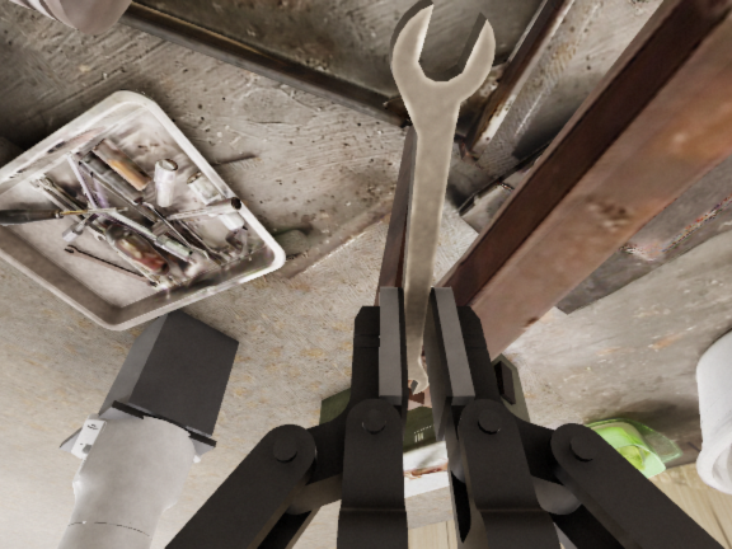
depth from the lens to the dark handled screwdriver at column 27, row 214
625 mm
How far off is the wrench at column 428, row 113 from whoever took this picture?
86 mm
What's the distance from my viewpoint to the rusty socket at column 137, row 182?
576 mm
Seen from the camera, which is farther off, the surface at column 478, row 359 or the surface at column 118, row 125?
the surface at column 118, row 125
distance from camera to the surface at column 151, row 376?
691 mm
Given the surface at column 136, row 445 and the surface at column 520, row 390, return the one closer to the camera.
the surface at column 136, row 445
